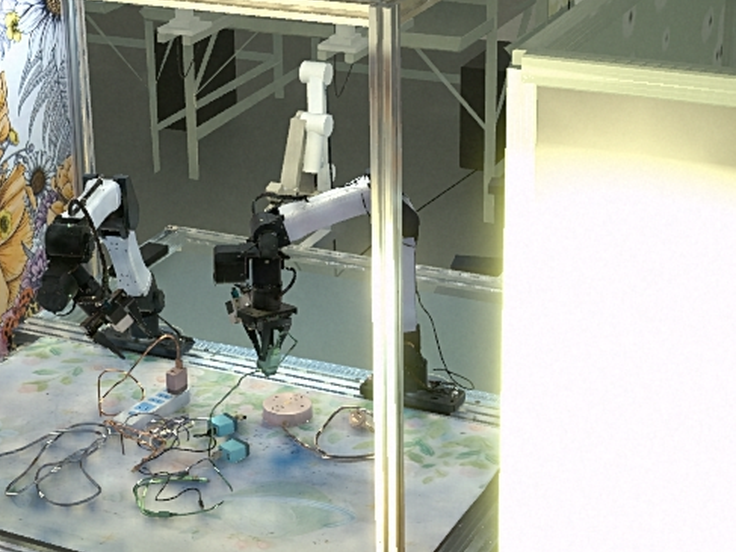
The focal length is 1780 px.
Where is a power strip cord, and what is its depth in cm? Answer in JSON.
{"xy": [68, 430], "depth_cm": 340.1}
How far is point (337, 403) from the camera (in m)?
3.492
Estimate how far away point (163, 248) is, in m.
4.228
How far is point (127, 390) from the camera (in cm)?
357.4
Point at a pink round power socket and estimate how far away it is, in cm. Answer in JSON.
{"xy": [281, 413], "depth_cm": 339.6}
